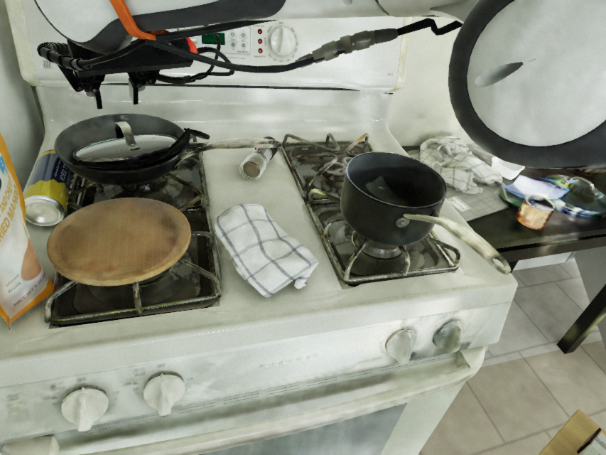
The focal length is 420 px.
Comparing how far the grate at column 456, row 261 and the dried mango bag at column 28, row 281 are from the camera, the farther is the grate.
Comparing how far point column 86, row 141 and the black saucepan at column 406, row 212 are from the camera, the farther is point column 86, row 141.
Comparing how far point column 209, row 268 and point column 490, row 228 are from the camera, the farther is point column 490, row 228.
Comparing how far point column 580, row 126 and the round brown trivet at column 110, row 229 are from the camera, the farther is the round brown trivet at column 110, row 229.
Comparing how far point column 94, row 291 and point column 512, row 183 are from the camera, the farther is point column 512, row 183.
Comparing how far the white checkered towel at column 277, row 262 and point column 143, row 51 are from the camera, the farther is the white checkered towel at column 277, row 262.
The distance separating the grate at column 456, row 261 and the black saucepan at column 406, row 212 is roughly 15.2 cm.
